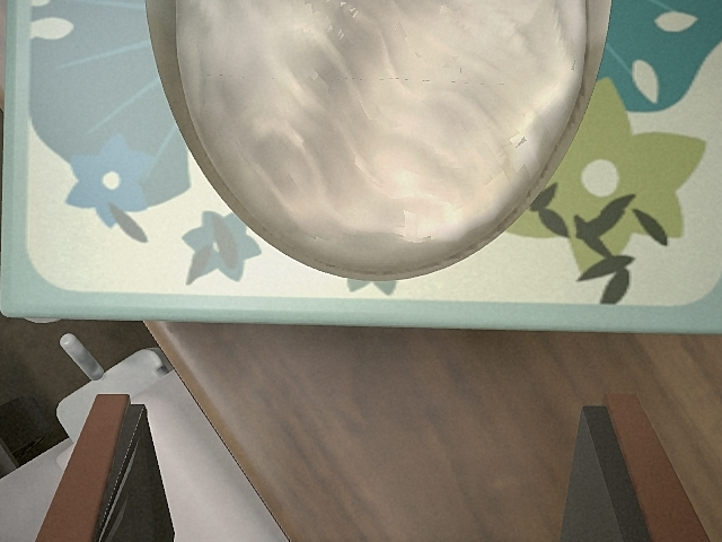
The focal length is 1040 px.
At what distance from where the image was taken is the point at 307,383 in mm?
283

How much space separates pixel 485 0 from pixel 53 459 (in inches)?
26.85

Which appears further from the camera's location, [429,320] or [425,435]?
[425,435]

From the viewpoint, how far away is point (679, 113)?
15.7 cm

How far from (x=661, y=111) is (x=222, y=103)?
6.6cm

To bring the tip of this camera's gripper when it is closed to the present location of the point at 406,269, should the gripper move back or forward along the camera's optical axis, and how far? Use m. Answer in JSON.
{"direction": "forward", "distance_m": 0.024}

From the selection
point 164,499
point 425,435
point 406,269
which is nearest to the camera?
point 164,499

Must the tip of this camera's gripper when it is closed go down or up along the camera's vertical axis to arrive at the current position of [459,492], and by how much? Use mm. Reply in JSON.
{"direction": "down", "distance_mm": 32}

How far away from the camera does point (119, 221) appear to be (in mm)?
155

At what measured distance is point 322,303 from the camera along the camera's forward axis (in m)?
0.155

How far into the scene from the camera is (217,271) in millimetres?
155

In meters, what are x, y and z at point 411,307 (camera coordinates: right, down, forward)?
(0.007, 0.005, 0.156)

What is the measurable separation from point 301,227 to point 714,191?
0.062m

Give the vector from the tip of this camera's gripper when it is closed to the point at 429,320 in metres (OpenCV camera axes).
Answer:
(0.010, -0.020, 0.013)

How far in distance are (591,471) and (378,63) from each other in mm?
66

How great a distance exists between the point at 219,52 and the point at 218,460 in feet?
1.986

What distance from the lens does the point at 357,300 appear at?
156mm

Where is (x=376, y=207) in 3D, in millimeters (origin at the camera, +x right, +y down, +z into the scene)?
(2, -9, 154)

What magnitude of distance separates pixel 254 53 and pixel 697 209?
2.76 inches

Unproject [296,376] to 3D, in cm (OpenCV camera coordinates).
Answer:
(-1.8, 2.9, 28.3)

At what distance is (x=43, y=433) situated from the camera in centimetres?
102.1

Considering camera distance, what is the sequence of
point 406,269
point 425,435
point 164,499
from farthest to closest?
point 425,435
point 406,269
point 164,499

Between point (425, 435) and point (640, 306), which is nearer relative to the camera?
point (640, 306)

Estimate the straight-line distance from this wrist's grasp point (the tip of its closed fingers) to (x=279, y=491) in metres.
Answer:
0.145

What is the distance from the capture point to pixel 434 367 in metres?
0.284

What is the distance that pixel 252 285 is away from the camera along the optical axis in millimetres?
155

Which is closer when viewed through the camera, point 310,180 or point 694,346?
point 310,180
